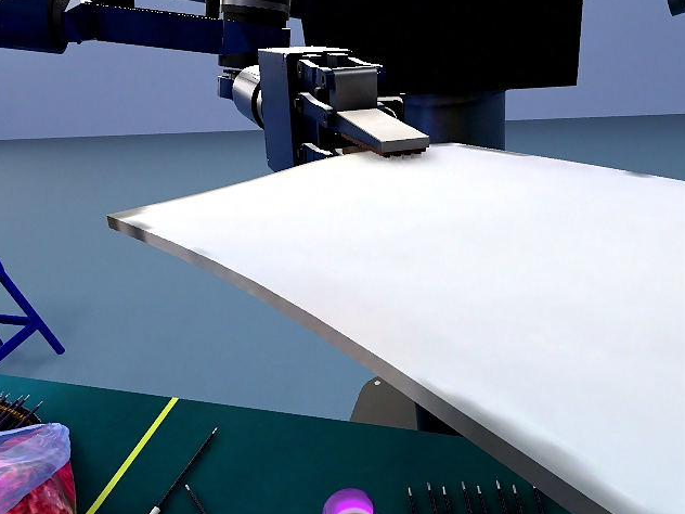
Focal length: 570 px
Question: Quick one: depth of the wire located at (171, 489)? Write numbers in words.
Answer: six hundred thirty-seven millimetres

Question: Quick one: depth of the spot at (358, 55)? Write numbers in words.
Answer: six hundred twenty-six millimetres

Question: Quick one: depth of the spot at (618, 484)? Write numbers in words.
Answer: sixty-eight millimetres

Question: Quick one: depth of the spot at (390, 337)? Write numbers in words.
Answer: one hundred two millimetres

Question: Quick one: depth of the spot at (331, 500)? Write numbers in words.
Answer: two hundred seventy-four millimetres

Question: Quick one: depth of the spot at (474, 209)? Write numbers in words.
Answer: one hundred seventy millimetres

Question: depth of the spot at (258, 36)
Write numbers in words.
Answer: four hundred ninety-two millimetres

